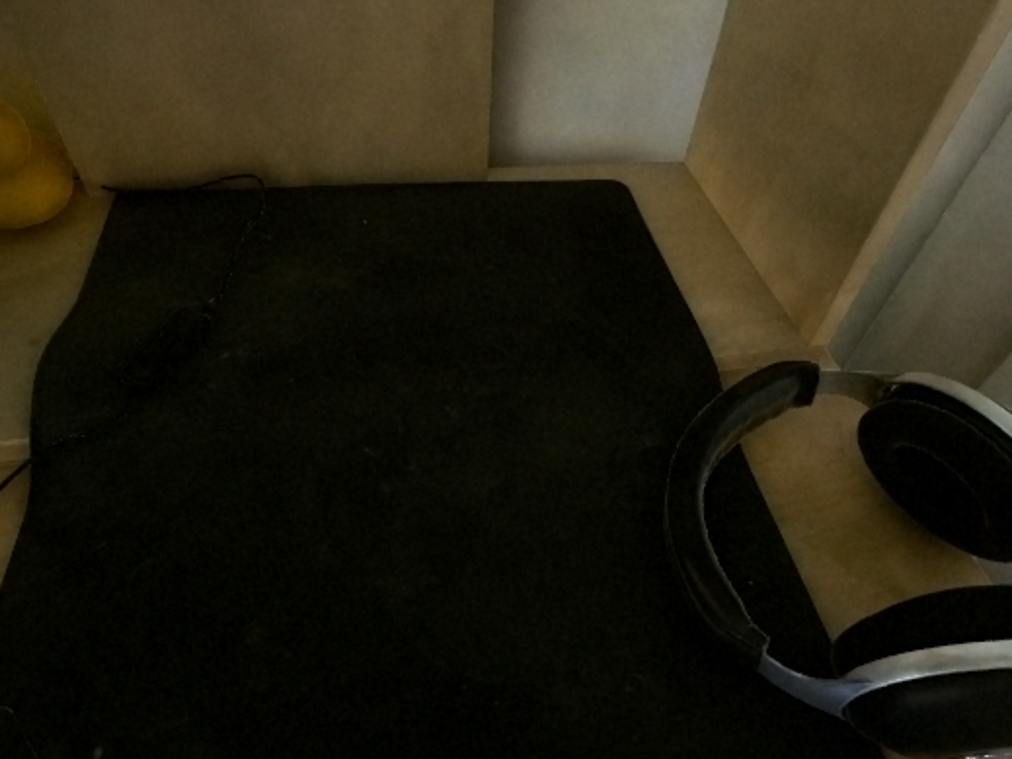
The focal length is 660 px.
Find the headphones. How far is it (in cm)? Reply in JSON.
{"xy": [946, 459], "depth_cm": 33.8}
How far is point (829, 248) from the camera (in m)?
0.444
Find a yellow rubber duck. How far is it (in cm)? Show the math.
Location: (6, 176)
Endpoints: (6, 103), (6, 228)
Span in pixels = 228 - 103 = 125 px
Actual span: about 8.0 cm
Depth = focal length * actual span / span in pixels = 660 * 8.0 / 125 = 42.2 cm
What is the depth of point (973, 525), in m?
0.369
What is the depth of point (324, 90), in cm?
47.7
